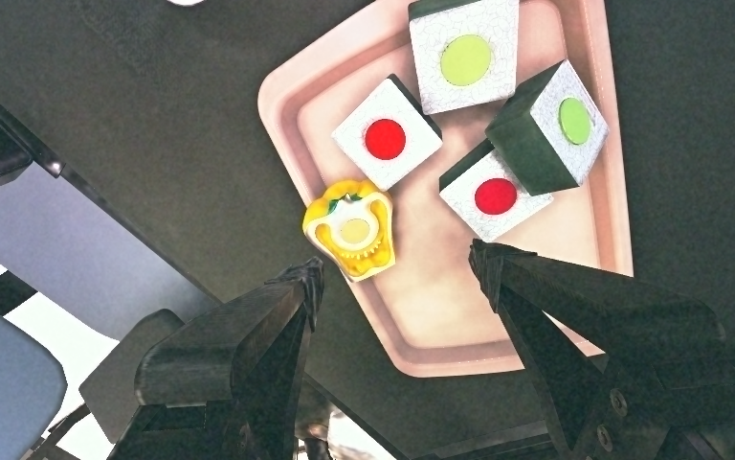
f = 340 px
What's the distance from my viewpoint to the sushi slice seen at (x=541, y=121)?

Roughly 122 millimetres.

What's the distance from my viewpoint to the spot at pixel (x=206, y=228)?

Roughly 225 millimetres.

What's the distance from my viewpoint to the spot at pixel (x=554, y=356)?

Roughly 102 millimetres.

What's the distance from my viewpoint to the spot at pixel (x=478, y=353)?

Roughly 230 millimetres.

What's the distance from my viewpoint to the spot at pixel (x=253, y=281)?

Roughly 242 millimetres.

